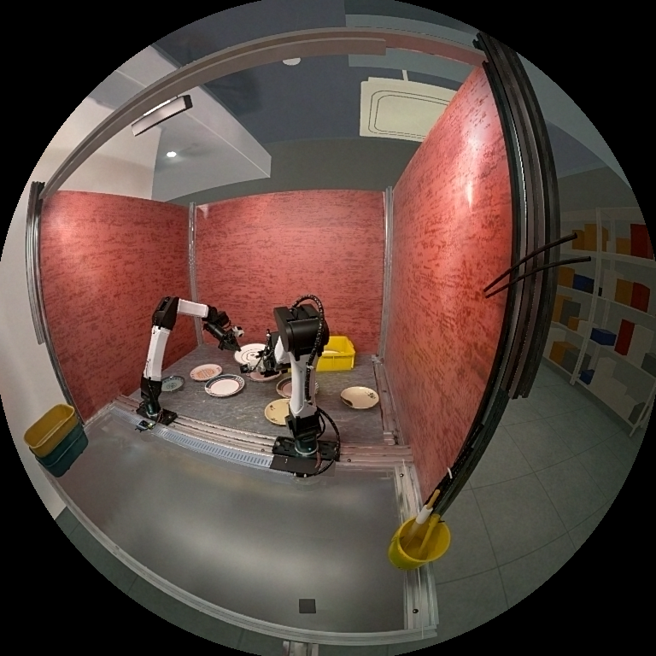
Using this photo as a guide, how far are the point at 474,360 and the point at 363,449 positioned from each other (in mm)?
452

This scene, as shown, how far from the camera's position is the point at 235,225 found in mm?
1183

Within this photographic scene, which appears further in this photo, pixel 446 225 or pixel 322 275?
pixel 322 275

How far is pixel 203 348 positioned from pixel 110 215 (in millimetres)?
975

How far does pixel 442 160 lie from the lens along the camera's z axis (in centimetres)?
39.0

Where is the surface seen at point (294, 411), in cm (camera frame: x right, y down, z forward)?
(-8.5, 21.1, 55.4)

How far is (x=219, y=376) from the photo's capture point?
98.1cm

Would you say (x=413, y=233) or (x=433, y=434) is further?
(x=413, y=233)

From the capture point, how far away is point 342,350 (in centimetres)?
132.1

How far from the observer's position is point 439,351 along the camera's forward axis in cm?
48.3

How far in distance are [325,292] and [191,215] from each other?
39.26 inches

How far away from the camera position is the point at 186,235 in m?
1.181

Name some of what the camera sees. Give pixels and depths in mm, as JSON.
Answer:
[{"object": "cream plate", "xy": [365, 395], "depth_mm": 898}, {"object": "white plate", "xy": [211, 371], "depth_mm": 1039}, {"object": "white handled stick", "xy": [418, 520], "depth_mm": 284}]

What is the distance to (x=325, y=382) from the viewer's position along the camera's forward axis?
1.012 meters

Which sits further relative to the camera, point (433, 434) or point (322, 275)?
point (322, 275)

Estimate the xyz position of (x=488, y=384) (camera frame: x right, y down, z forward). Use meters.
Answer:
(0.221, 0.079, 0.259)

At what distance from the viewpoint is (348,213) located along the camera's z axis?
3.659 ft

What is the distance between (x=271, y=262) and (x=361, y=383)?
807mm
